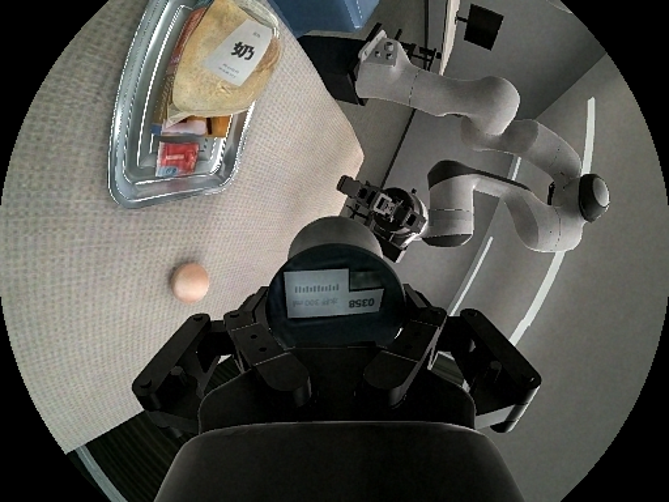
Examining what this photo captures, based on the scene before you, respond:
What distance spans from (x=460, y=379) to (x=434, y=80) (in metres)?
1.365

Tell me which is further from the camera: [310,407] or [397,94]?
[397,94]

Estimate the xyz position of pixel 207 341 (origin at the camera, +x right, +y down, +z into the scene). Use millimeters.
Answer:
(-60, 43, 93)

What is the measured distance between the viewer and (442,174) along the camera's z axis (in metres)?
0.409

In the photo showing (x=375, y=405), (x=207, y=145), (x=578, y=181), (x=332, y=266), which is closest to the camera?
(x=375, y=405)

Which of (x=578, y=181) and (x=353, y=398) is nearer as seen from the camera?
(x=353, y=398)

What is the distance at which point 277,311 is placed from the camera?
124 mm

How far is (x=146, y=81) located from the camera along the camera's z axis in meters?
0.125

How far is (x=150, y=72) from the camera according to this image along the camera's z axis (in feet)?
0.401

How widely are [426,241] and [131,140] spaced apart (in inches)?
19.65

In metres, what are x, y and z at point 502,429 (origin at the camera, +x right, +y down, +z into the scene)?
(0.060, 0.064, 0.050)

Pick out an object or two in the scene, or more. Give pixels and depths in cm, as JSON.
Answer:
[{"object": "metal tray", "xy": [214, 170], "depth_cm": 27.5}, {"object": "small red packet", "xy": [167, 157], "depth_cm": 18.8}]

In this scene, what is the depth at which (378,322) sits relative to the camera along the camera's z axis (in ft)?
0.415

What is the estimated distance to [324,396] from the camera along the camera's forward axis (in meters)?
0.057

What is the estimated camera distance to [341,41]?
440 mm

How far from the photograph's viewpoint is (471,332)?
85 mm

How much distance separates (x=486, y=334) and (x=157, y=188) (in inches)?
11.80

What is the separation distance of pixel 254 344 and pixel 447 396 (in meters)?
0.064
